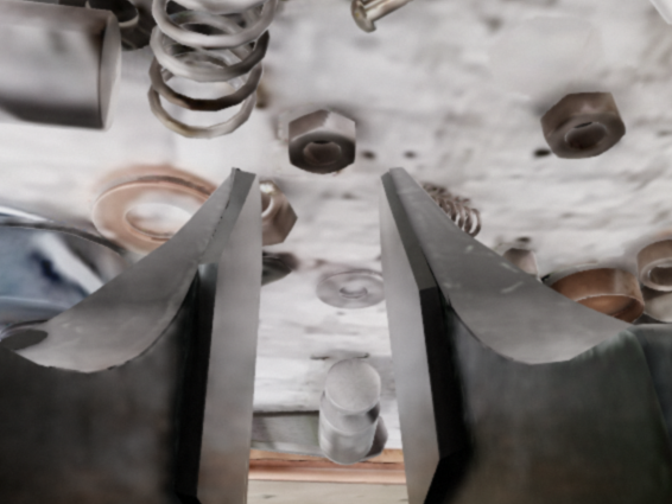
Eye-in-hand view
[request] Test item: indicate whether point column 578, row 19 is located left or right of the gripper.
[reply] Right.
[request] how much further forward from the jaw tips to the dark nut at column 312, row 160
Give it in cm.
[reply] 0.7 centimetres.
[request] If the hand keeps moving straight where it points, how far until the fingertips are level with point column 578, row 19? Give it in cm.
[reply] 1.4 centimetres.
